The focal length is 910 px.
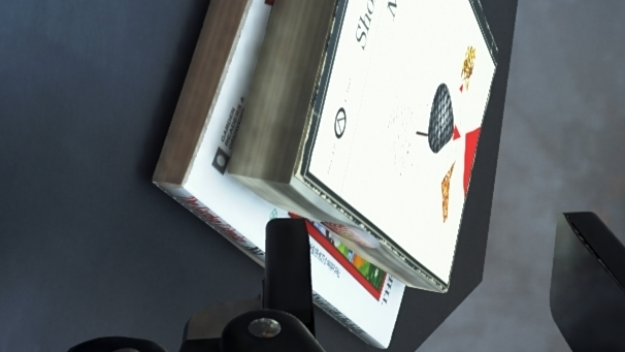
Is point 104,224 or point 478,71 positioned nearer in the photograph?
point 104,224

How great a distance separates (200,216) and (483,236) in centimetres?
38.5

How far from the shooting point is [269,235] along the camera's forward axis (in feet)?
0.512

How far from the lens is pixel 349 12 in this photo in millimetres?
214

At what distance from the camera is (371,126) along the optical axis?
0.242 meters

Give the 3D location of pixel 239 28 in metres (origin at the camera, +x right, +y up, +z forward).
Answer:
(-0.016, 0.033, 0.201)

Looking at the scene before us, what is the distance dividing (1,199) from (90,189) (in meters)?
0.025

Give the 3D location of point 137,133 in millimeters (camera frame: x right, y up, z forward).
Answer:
(-36, 9, 189)

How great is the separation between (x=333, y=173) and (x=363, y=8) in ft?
0.136

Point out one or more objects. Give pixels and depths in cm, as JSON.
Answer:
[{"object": "book", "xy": [365, 53], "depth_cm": 22.9}]

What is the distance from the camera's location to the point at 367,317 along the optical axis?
328mm

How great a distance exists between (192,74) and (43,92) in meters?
0.046

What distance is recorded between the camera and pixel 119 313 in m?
0.193

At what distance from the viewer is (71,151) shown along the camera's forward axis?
17.0 cm

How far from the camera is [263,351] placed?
0.382 feet

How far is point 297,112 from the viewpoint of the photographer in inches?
7.93

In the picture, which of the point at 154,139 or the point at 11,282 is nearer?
the point at 11,282

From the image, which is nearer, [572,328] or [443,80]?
[572,328]
